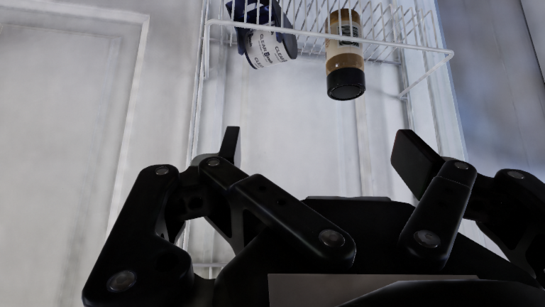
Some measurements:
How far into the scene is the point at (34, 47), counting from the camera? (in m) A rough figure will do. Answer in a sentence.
The distance between the lens and the point at (34, 47) is 0.38 m.

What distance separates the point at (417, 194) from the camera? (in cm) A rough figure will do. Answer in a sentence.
Relative to the camera, the point at (417, 194) sits at a depth of 14 cm.

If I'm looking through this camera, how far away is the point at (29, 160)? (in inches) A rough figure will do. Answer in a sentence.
From the viewpoint of this photo, the point at (29, 160) is 13 in away.

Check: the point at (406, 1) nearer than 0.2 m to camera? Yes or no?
No

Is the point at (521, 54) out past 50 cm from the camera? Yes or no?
Yes

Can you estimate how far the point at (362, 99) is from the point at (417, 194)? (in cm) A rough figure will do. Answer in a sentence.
Between the point at (417, 194) and the point at (362, 99), the distance is 33 cm.

